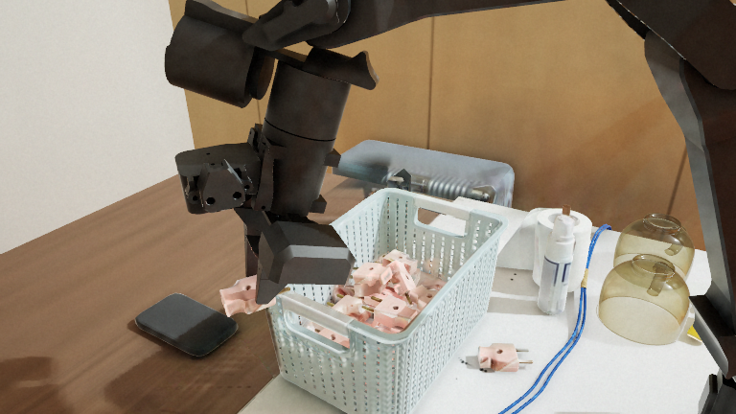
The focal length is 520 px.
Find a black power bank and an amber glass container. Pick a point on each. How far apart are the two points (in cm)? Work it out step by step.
Black power bank: pixel (204, 329), depth: about 66.3 cm
Amber glass container: pixel (654, 311), depth: about 59.8 cm
Gap in the image plane: about 54.2 cm
Depth gap = 66.3 - 59.8 = 6.5 cm
Distance = sqrt(gap in the image plane^2 + depth gap^2) = sqrt(54.2^2 + 6.5^2) = 54.6 cm
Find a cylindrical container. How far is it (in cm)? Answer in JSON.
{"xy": [562, 245], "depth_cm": 62.5}
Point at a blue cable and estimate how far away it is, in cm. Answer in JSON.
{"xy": [583, 288], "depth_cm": 69.2}
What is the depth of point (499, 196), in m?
1.284
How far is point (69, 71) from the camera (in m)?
1.564
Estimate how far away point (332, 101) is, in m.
0.372
